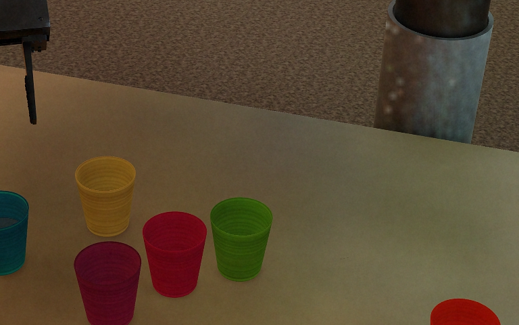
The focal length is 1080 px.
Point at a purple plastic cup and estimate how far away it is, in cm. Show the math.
Position in the image: (113, 294)
Edges: (78, 283), (138, 283)
Size in the image = 138 - 78 = 60 px
True size: about 6.7 cm
Distance = focal length * true size / size in the image = 1080 * 6.7 / 60 = 120.6 cm
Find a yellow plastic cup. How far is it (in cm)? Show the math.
Position in the image: (107, 179)
Edges: (105, 156), (105, 236)
Size in the image = 236 - 156 = 80 px
True size: about 10.3 cm
Distance = focal length * true size / size in the image = 1080 * 10.3 / 80 = 139.1 cm
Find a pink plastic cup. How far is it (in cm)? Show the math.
Position in the image: (177, 242)
Edges: (174, 211), (174, 297)
Size in the image = 297 - 211 = 86 px
True size: about 10.3 cm
Distance = focal length * true size / size in the image = 1080 * 10.3 / 86 = 129.3 cm
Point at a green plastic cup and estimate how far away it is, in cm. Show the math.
Position in the image: (249, 239)
Edges: (226, 278), (245, 197)
Size in the image = sqrt((245 - 226)^2 + (278 - 197)^2) = 83 px
True size: about 10.1 cm
Distance = focal length * true size / size in the image = 1080 * 10.1 / 83 = 131.4 cm
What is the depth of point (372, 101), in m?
3.080
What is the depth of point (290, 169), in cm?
152.1
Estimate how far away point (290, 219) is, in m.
1.428
